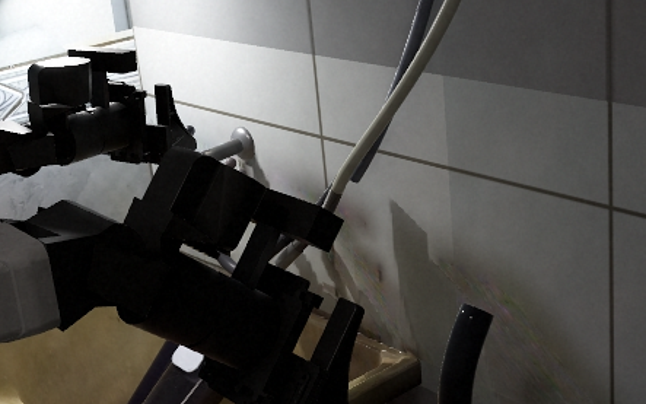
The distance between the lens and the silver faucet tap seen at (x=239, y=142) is 1.53 metres.
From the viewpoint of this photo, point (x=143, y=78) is 1.71 metres away.
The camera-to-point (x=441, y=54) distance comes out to 1.20 metres.
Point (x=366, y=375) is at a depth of 1.38 metres.
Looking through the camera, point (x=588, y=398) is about 1.19 metres away.
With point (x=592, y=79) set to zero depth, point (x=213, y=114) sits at 0.53 metres.
